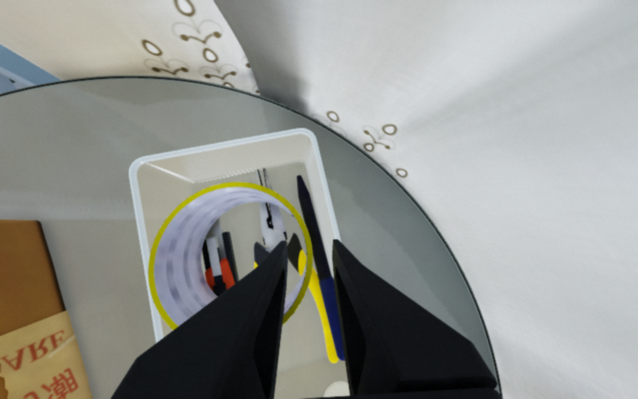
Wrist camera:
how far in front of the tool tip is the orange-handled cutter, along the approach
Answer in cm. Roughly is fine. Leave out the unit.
3
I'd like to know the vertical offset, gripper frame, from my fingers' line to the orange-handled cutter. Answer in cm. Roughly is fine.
down by 3
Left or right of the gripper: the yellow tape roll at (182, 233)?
left
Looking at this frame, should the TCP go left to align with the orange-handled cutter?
yes
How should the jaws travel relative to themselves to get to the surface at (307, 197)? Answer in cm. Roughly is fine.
left by 0 / up by 0 / forward by 6
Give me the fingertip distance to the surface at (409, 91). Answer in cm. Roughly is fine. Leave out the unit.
10
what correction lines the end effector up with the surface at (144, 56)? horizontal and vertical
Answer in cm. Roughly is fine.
left by 13 / up by 10
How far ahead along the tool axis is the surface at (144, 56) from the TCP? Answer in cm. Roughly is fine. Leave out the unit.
12
